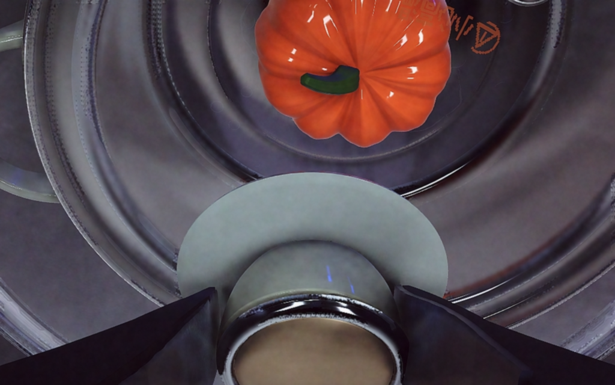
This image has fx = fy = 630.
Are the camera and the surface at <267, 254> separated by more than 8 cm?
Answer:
yes
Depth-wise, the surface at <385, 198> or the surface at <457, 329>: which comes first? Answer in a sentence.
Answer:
That would be the surface at <457, 329>.
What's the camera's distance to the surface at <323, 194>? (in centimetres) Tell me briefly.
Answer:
About 15 cm.
